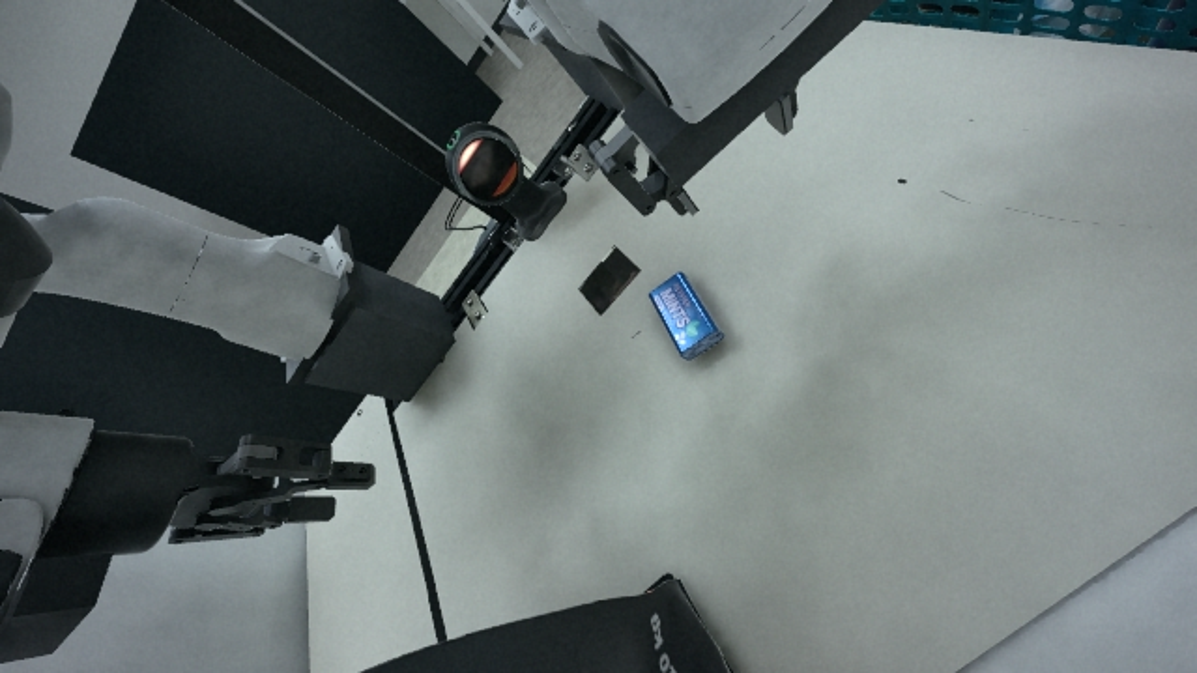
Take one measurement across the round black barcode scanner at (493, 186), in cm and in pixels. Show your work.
Real span ≈ 8.0 cm
Opposite edges: (477, 203), (521, 160)
Span in pixels = √((521 - 477)² + (203 - 160)²) = 62 px
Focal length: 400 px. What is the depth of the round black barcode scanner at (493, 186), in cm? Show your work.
Distance = focal length × real span / span in pixels = 400 × 8.0 / 62 = 51.6 cm
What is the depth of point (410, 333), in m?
0.584
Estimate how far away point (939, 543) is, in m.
0.239
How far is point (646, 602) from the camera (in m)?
0.275
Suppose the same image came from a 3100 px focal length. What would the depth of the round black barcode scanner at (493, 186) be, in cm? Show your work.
Distance = focal length × real span / span in pixels = 3100 × 8.0 / 62 = 400.0 cm
